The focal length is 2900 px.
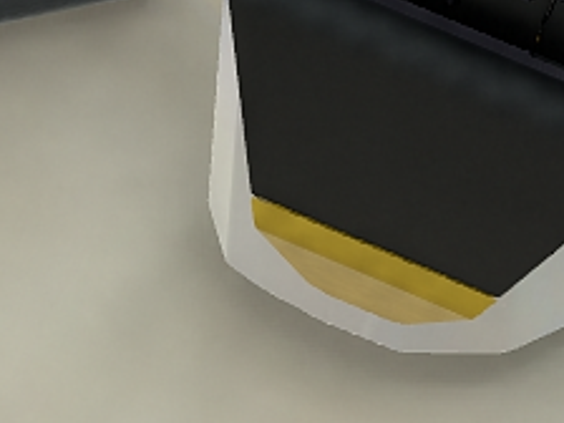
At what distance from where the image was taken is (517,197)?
377mm

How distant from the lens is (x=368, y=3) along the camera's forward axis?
37.1 cm

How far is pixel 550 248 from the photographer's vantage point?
380 millimetres

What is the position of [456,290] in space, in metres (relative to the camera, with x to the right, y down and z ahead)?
(0.023, 0.011, 0.388)

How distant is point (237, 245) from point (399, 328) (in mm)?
30

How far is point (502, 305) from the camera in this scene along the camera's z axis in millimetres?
427

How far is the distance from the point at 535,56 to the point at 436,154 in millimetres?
18

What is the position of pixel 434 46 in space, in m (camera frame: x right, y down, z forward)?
(0.019, -0.021, 0.369)

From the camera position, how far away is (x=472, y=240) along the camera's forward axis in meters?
0.383

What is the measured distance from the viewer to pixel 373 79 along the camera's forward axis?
37.3 centimetres

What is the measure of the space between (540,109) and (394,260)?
0.109 ft

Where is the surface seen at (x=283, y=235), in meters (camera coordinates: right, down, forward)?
(0.000, 0.003, 0.392)

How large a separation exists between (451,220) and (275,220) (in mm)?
25

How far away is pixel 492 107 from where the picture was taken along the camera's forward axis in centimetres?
37.0

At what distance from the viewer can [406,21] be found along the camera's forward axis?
0.370 m

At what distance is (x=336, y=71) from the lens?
37.4 cm
